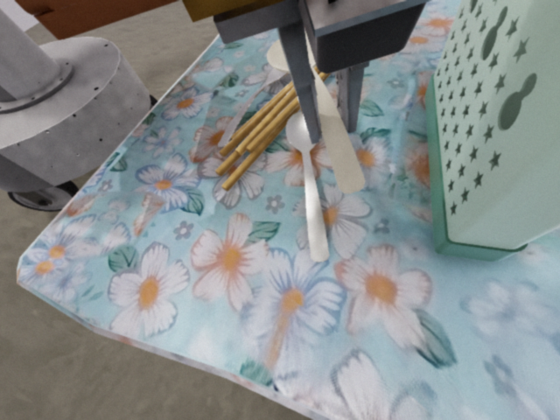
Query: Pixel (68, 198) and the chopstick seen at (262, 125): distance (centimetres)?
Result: 96.6
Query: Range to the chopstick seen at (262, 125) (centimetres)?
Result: 26.3
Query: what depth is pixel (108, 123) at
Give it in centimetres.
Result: 71.6
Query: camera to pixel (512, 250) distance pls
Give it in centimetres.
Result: 14.3
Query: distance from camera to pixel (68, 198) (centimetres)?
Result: 91.6
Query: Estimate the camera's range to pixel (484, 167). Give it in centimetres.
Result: 12.1
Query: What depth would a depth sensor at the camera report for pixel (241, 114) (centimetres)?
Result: 28.3
